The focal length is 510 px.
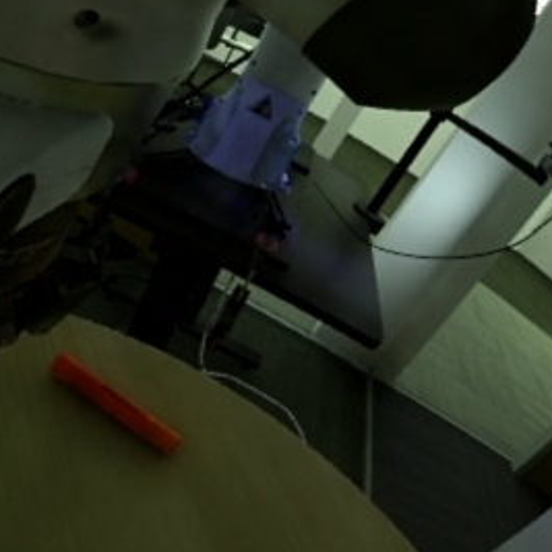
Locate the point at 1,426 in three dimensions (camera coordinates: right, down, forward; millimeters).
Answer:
(-192, 94, 306)

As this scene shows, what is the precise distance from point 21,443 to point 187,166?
0.585 m

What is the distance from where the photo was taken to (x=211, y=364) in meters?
1.699

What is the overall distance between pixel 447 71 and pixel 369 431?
5.867 feet

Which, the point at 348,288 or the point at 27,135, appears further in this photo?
the point at 348,288

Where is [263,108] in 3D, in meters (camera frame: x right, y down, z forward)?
(-0.016, -0.236, 0.691)

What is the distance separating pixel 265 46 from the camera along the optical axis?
0.671 meters

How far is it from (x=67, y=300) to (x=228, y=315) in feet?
1.292

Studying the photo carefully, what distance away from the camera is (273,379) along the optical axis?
1804 mm

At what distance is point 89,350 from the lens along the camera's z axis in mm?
413

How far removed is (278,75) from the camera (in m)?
0.672

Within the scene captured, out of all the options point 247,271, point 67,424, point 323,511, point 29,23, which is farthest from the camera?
point 247,271

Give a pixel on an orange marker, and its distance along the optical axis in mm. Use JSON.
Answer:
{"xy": [83, 377], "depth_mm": 362}

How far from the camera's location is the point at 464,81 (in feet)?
0.560

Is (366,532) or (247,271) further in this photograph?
(247,271)

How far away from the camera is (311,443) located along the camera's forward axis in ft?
5.277

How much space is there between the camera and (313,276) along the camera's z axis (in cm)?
72.8

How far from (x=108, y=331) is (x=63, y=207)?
1.004ft
